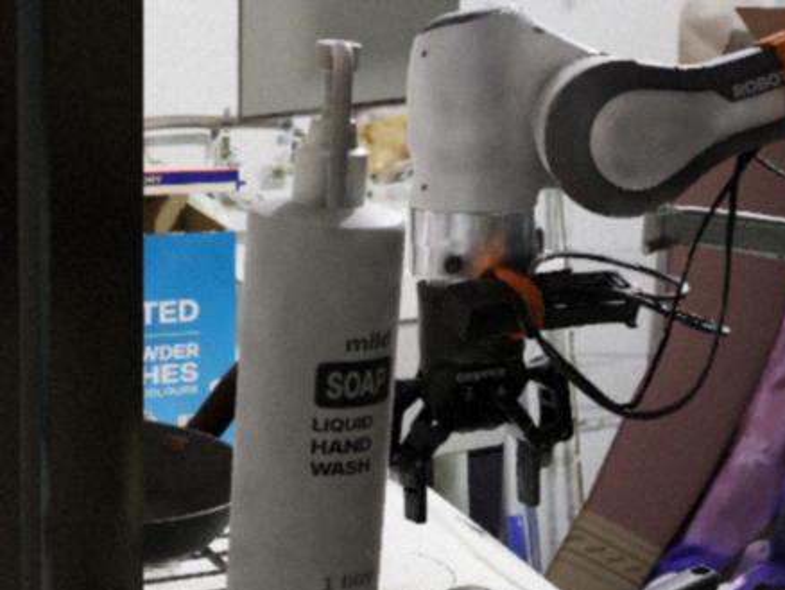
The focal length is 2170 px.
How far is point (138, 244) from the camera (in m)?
0.611
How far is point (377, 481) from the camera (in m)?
1.099
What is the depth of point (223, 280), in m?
2.279
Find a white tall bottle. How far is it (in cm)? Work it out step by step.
Pixel: (321, 271)
Edges: (240, 328), (397, 337)
Size in the image = √((397 − 240)² + (337 − 328)²) = 157 px
True size ≈ 7.8 cm
Distance from the camera = focal length × true size ÷ size in the image = 2170 × 7.8 ÷ 157 = 107.8 cm
